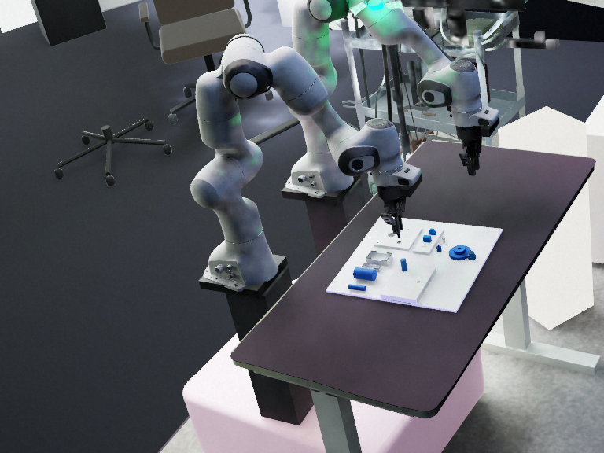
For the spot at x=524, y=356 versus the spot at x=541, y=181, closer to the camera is the spot at x=541, y=181.
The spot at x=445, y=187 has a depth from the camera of 307 centimeters.
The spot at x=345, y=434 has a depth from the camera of 249 centimeters.
